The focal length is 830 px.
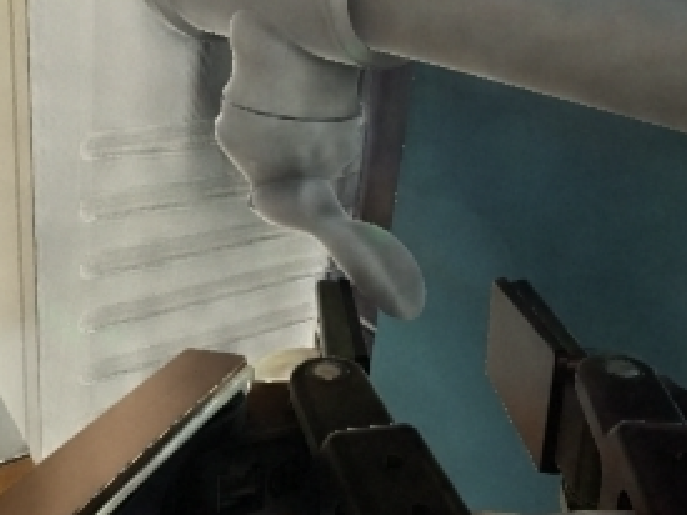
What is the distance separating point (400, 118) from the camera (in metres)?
0.271

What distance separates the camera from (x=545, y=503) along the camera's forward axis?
0.206m

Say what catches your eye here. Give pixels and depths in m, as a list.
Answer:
- tap lever [283,191]: 0.195 m

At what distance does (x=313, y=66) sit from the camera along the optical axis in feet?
0.601

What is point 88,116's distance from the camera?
8.52 inches

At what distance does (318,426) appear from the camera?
4.37 inches

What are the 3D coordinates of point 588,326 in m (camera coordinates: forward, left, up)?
(0.186, -0.053, -0.015)

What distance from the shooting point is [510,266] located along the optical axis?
7.94 inches

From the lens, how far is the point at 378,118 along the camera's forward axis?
0.279 metres

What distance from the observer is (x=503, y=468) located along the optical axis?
0.216 m

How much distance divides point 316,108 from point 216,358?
8.4 cm

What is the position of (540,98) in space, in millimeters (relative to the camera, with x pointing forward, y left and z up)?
(186, -43, 35)
